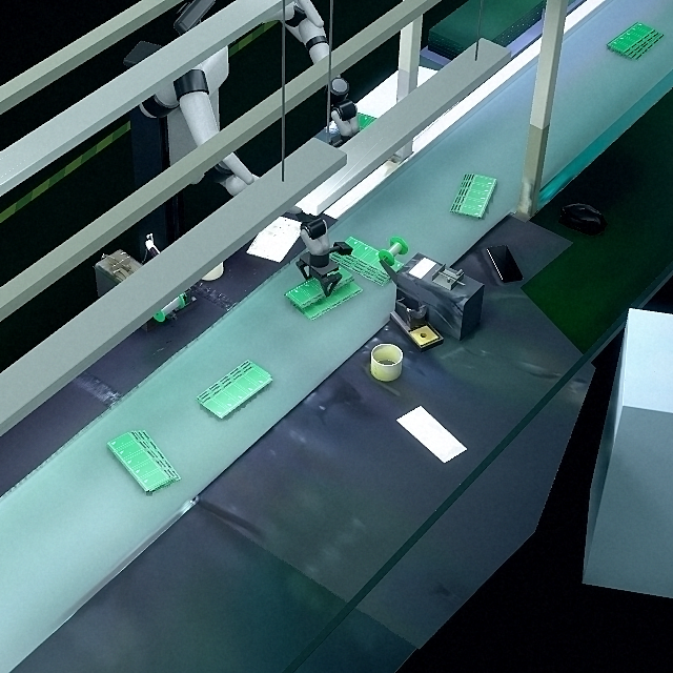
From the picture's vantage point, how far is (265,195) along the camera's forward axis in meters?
3.113

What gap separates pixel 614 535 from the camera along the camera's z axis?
4466 millimetres

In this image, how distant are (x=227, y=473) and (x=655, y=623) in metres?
1.431

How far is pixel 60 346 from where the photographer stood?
279.3cm

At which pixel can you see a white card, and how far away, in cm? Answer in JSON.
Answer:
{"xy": [427, 431], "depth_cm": 405.7}

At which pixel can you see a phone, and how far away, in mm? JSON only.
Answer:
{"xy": [503, 267], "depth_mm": 4514}

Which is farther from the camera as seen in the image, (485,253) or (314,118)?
(314,118)

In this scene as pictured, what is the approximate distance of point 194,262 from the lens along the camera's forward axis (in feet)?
9.723

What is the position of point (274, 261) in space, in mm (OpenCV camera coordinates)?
(-177, -216, 4515)

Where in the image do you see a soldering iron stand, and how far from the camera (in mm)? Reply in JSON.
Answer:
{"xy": [404, 320], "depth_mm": 4315}

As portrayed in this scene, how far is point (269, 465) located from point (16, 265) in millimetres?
1973

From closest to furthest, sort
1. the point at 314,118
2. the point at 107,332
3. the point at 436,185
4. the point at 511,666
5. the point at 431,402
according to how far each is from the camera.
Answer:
the point at 107,332 < the point at 431,402 < the point at 511,666 < the point at 436,185 < the point at 314,118

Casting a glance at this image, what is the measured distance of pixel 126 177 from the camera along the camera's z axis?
595.4 centimetres

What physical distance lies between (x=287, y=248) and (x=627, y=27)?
167.8 cm

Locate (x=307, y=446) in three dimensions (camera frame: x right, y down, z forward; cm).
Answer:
(-7.4, 28.1, 401.0)

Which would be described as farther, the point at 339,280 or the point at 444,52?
the point at 444,52

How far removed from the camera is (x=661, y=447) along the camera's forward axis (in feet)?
13.730

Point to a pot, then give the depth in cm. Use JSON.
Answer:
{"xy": [390, 357], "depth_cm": 423.1}

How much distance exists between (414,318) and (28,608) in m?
1.322

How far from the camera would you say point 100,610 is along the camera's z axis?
3.629 metres

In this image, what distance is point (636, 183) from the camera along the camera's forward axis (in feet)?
15.831

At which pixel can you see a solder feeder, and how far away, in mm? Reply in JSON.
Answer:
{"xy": [425, 276], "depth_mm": 4271}
